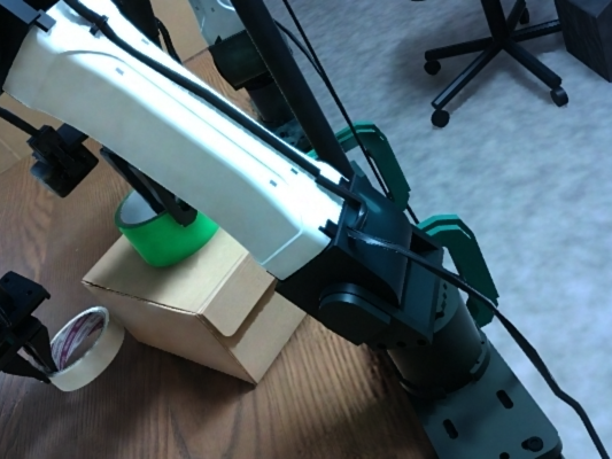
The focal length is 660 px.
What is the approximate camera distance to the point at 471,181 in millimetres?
1872

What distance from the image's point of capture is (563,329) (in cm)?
138.1

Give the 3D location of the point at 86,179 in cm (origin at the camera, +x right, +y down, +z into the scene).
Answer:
(-38.1, -8.7, 113.9)

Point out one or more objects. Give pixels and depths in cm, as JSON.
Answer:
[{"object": "white tape roll", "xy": [64, 339], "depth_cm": 71.4}]

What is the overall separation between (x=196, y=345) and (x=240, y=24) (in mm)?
385

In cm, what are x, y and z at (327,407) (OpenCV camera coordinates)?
(1.7, 14.3, 53.2)

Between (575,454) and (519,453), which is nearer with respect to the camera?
(519,453)

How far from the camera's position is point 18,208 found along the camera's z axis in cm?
118.7

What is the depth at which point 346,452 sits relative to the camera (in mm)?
493

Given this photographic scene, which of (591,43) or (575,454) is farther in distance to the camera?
(591,43)

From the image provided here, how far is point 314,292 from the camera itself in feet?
1.328

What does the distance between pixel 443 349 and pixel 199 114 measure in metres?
0.213

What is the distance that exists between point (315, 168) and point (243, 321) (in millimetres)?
216

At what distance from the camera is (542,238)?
1595 millimetres

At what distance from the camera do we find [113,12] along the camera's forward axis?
0.363 metres

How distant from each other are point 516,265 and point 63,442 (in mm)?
1184

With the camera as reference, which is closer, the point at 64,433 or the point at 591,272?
the point at 64,433

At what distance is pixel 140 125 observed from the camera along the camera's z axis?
1.176 feet
